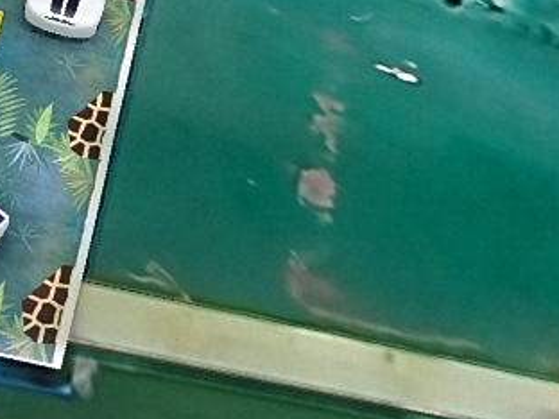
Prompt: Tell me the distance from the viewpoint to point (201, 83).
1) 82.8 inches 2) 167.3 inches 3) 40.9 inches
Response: 3)

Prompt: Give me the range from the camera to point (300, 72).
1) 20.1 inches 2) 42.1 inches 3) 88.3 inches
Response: 2)

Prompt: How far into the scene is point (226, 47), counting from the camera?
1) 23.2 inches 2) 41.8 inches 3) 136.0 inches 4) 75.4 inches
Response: 2)

